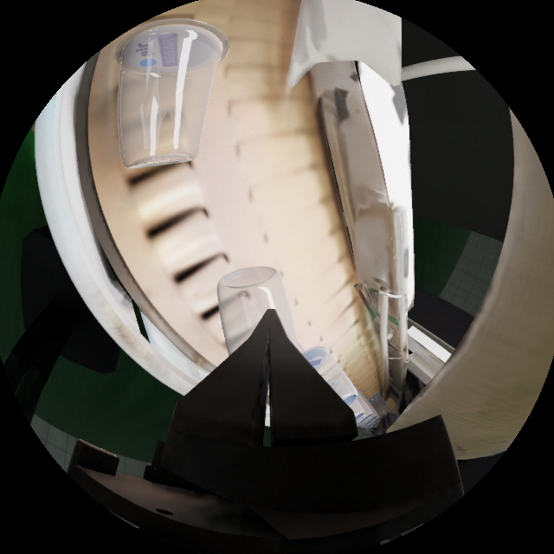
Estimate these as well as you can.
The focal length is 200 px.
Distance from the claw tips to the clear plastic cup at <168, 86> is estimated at 5.4 inches.
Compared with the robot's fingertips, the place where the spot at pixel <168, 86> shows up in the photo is higher.
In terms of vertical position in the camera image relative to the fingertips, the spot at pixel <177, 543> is further down.
